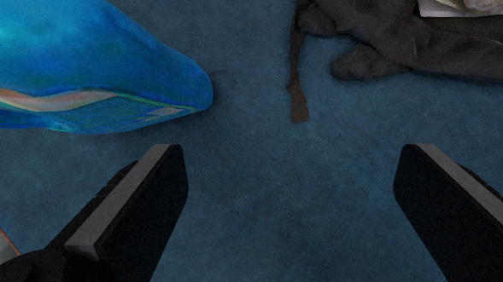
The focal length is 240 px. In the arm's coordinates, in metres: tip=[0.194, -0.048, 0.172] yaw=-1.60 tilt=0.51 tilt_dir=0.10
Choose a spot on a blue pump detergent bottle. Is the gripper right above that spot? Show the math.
Blue pump detergent bottle: at (52, 43)
Going straight down, the gripper lands at: (290, 146)
Error right in the picture ≈ -0.099 m
Error up in the picture ≈ 0.049 m
Picture right, in the arm's axes = (cos(yaw), sin(yaw)) = (cos(-1.60), sin(-1.60)) = (-0.029, -1.000)
Picture up, in the arm's axes = (-sin(yaw), cos(yaw)) = (1.000, -0.029)
Move = error right * picture right + error up * picture up = -0.099 * (-0.029, -1.000) + 0.049 * (1.000, -0.029) = (0.052, 0.098) m
Target = tip + move = (0.194, -0.048) + (0.052, 0.098) = (0.246, 0.050) m
Distance to move = sqrt(0.052^2 + 0.098^2) = 0.111 m
Lined up (within 0.02 m)? 0.111 >= 0.02, so no
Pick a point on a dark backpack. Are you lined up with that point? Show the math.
Dark backpack: at (366, 5)
Going straight down, the gripper lands at: (290, 146)
Error right in the picture ≈ 0.089 m
Error up in the picture ≈ 0.163 m
Picture right, in the arm's axes = (cos(yaw), sin(yaw)) = (cos(-1.60), sin(-1.60)) = (-0.029, -1.000)
Picture up, in the arm's axes = (-sin(yaw), cos(yaw)) = (1.000, -0.029)
Move = error right * picture right + error up * picture up = 0.089 * (-0.029, -1.000) + 0.163 * (1.000, -0.029) = (0.160, -0.094) m
Target = tip + move = (0.194, -0.048) + (0.160, -0.094) = (0.354, -0.142) m
Distance to move = sqrt(0.160^2 + (-0.094)^2) = 0.186 m
Lined up (within 0.02 m)? 0.186 >= 0.02, so no
